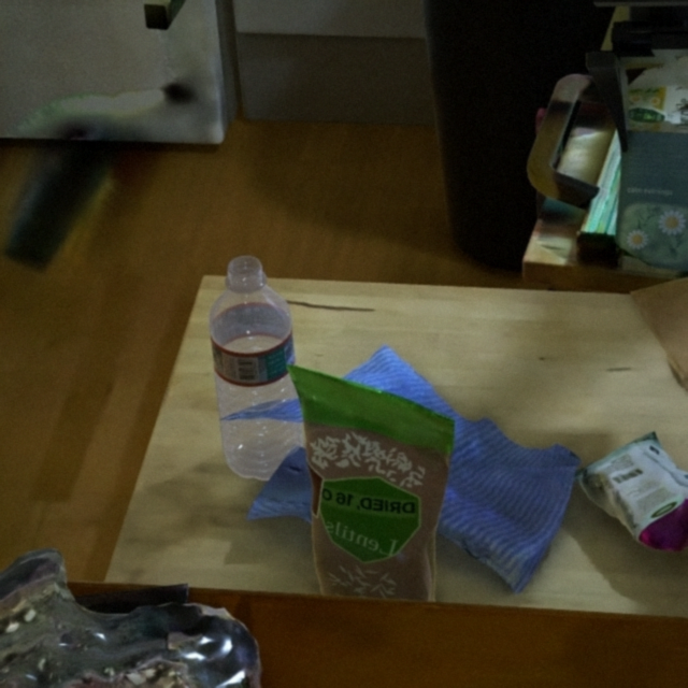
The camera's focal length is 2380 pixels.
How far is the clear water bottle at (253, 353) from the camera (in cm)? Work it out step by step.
Real size ≈ 12.5 cm
Edges: (242, 255), (260, 411)
Size in pixels = √((260 − 242)² + (411 − 255)²) = 157 px
Distance from the camera = focal length × real size ÷ size in pixels = 2380 × 12.5 ÷ 157 = 189.5 cm
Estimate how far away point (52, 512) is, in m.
3.21
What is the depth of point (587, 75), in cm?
246.6
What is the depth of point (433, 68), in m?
3.40
